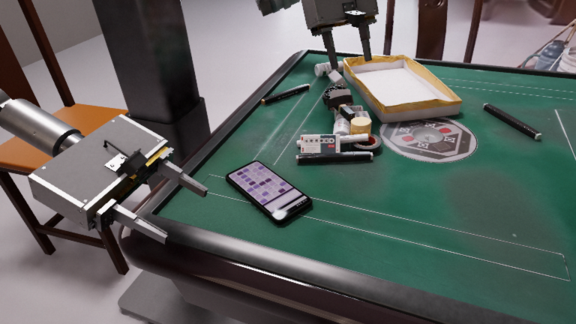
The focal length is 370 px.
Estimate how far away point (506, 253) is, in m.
0.524
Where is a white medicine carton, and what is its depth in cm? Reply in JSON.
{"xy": [325, 139], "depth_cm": 70.5}
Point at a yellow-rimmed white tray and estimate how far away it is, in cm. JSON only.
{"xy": [391, 98], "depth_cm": 91.8}
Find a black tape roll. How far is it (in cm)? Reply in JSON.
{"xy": [347, 99], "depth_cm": 79.6}
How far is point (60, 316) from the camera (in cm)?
130.2
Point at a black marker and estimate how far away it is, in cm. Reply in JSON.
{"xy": [340, 158], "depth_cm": 70.7}
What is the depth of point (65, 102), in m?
1.506
